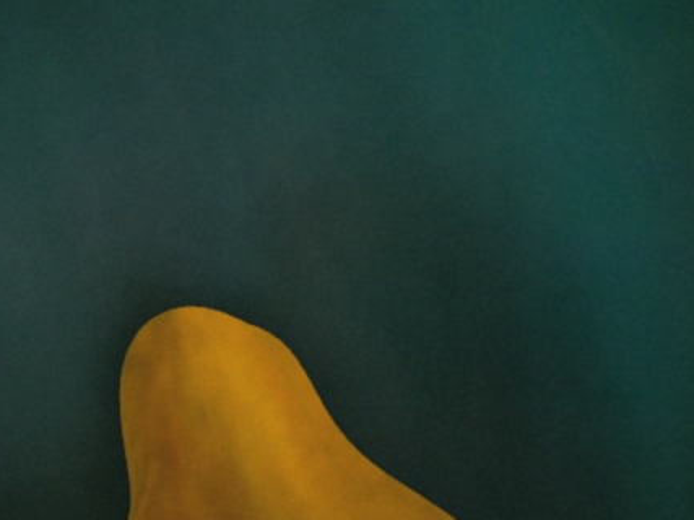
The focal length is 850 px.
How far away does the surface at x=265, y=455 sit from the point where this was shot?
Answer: 8.6 centimeters.
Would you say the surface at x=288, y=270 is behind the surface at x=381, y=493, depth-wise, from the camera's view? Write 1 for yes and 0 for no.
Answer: 1
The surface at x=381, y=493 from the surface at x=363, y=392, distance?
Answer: 4.1 centimeters.
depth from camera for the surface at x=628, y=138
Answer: 16.7 centimeters.
